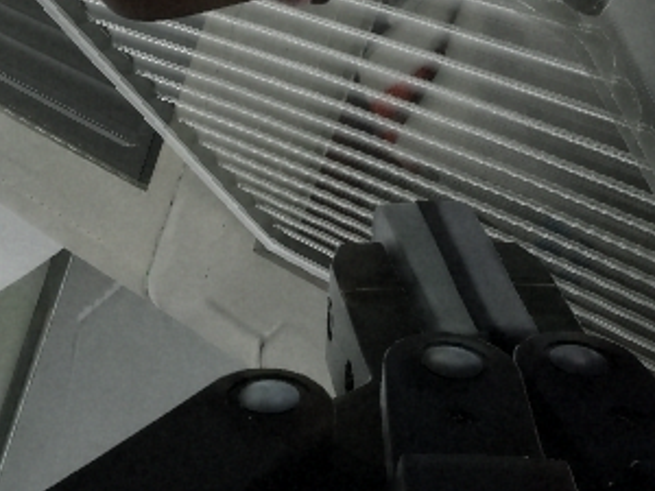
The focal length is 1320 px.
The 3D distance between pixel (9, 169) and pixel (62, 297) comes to 472 millimetres.
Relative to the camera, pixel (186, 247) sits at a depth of 454 millimetres.
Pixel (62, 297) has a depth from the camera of 993 millimetres.
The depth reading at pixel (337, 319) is 153 millimetres.
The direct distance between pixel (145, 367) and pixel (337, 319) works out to 782 millimetres.
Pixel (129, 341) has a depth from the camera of 934 millimetres.
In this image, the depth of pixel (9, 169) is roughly 532 millimetres.
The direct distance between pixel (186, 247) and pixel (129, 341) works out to 494 millimetres.
